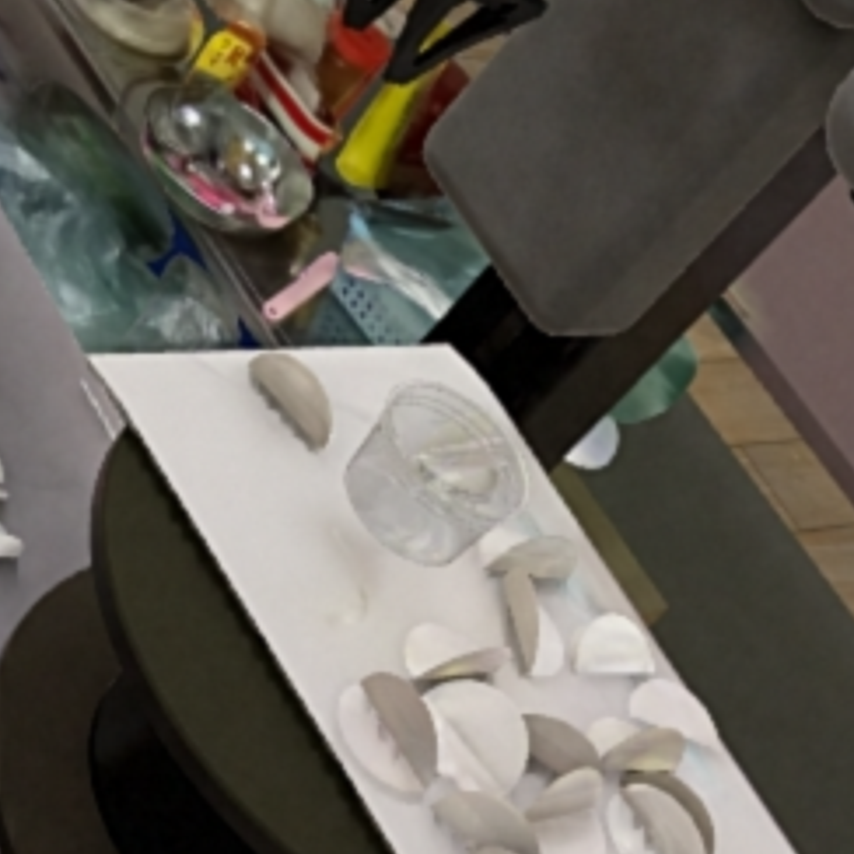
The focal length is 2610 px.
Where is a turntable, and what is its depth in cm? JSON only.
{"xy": [194, 747], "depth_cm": 97.4}
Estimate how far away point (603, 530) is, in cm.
239.2
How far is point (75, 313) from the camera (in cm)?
254.1
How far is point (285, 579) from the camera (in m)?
1.06
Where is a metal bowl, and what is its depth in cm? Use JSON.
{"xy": [295, 180], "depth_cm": 257.4}
